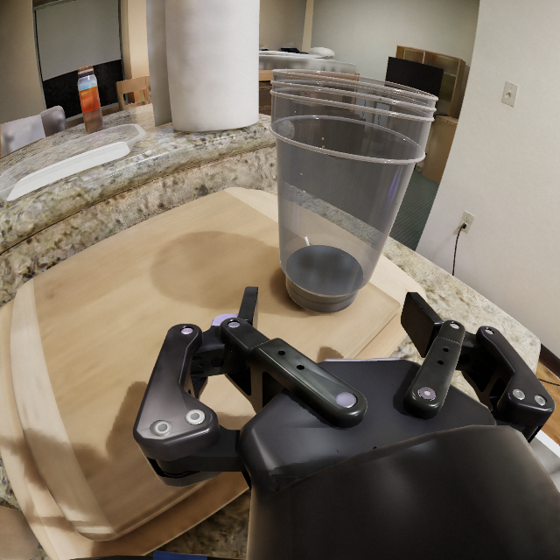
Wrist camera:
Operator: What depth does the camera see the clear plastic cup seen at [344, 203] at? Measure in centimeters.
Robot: 14.8cm.
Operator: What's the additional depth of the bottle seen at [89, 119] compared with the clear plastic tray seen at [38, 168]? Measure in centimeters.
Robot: By about 12.2cm.
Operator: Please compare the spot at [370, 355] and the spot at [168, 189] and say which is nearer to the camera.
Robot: It's the spot at [370, 355].
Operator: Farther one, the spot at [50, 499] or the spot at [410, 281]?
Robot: The more distant is the spot at [410, 281].
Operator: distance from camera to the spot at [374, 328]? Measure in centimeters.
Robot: The spot at [374, 328] sits about 22.4cm away.
